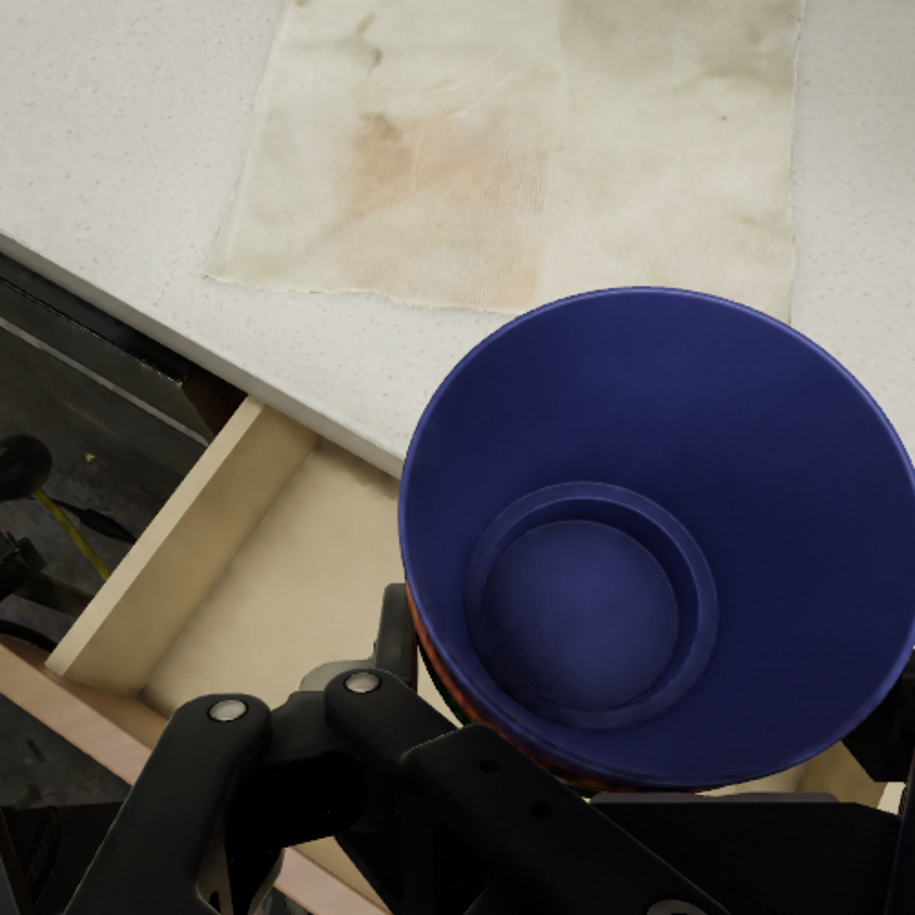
How broad is the blue cup at column 735, row 511, in inches? Reply in plain English.
About 3.1 inches.
Looking at this photo, what's the depth of the blue cup at column 735, row 511, in inches? Reply in plain English.
About 6.3 inches from the camera.
